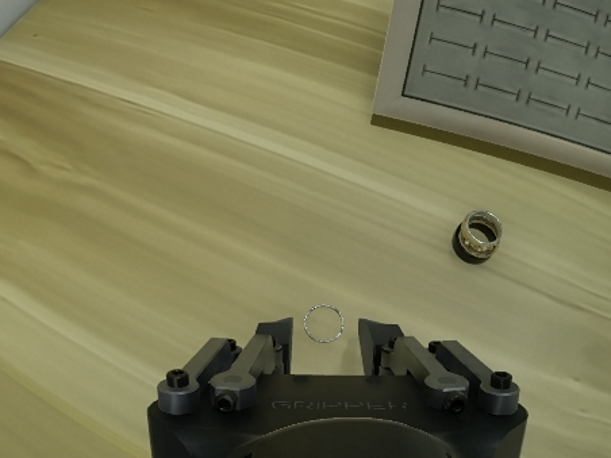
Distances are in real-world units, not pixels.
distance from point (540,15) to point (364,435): 9.8 inches.
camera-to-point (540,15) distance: 9.7 inches.
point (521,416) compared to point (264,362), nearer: Point (521,416).
